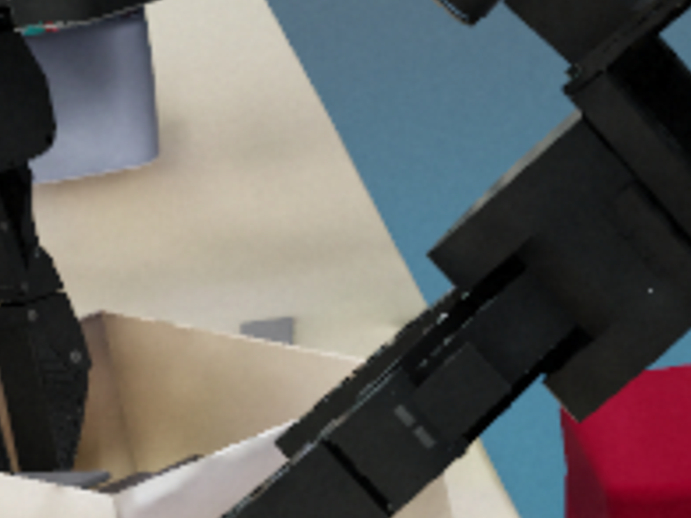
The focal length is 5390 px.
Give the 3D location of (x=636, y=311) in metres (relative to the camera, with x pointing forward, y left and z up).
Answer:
(1.258, -0.068, -0.012)

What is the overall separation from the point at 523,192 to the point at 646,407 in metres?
2.225

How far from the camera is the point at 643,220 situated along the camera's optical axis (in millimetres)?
1255

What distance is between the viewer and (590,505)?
11.221 feet

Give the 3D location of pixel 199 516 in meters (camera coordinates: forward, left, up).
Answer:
(2.117, 0.057, -0.101)

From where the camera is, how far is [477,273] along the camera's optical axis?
1.266m

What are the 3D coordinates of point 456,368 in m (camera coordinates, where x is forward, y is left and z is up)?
(1.247, -0.026, -0.025)

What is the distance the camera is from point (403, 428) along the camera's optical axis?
1.244m

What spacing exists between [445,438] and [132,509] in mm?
850

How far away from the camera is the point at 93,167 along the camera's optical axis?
9.711ft

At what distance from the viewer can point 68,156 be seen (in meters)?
2.955

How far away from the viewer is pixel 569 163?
1.257 m

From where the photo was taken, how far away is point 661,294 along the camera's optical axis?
125.8cm

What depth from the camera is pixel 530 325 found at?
4.147 ft
